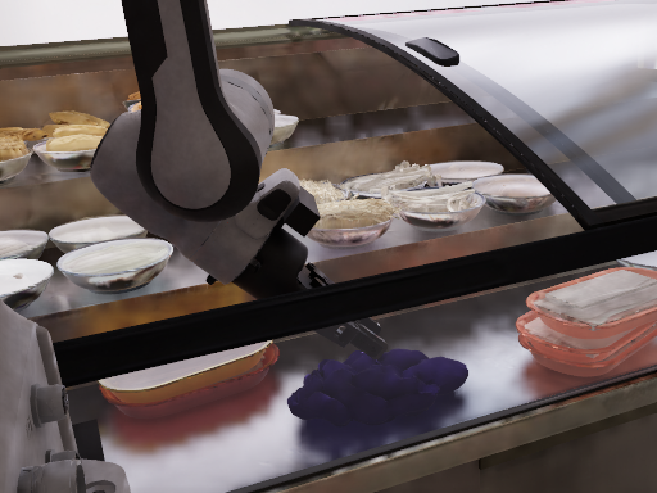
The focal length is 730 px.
How far from the camera would you say pixel <77, 335> is (inches)?
=> About 34.0 inches.
Quick one: pixel <359, 306> nearer the lens than pixel <1, 478>?
=> No.
camera to pixel <284, 111> longer than camera to pixel <211, 266>?
=> Yes.
